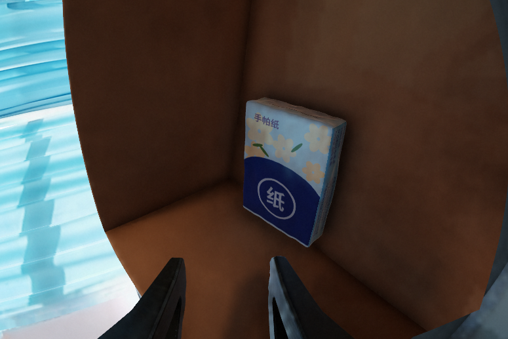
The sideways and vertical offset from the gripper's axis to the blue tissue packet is three centimetres right and two centimetres up.
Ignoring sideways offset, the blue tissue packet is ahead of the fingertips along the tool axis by five centimetres.
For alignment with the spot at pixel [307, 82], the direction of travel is right.
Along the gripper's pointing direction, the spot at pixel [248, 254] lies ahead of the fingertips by four centimetres.
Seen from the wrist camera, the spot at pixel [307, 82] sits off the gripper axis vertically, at five centimetres up.
